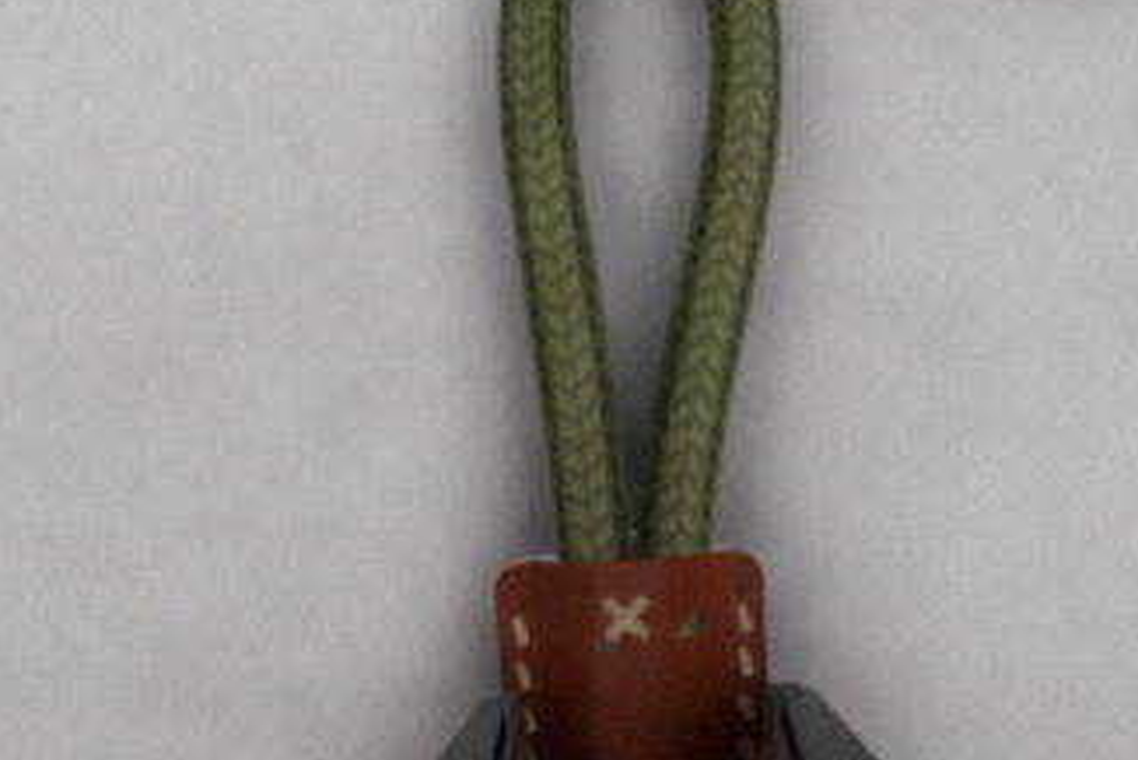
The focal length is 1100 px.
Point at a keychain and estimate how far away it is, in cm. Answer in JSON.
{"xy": [649, 691], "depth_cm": 9.2}
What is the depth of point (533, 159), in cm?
9.5
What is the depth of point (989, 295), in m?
0.10
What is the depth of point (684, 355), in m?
0.09
